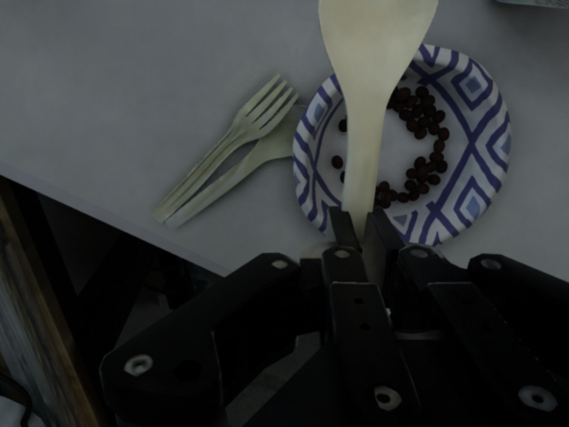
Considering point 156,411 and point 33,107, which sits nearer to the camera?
point 156,411

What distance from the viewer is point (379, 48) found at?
14.3 centimetres

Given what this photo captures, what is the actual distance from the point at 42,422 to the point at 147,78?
0.44 m

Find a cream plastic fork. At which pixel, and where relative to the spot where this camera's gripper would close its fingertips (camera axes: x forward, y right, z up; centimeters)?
(179, 196), offset (16.4, -10.7, 2.0)

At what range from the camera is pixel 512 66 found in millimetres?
313

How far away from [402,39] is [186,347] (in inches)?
4.50

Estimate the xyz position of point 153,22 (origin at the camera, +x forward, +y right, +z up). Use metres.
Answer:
(0.292, -0.087, 0.127)

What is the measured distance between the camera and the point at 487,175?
310 mm

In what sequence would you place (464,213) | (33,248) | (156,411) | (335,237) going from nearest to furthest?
(156,411)
(335,237)
(464,213)
(33,248)

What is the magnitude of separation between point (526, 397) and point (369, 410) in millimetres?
27

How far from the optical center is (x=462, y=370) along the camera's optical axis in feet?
0.29

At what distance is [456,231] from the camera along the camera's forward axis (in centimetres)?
31.9

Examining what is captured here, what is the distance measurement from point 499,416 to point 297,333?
0.06m

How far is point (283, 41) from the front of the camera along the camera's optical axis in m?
0.30

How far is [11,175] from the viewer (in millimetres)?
328

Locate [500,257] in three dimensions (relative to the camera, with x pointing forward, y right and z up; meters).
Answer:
(0.125, 0.061, -0.013)

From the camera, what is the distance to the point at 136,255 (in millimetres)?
876
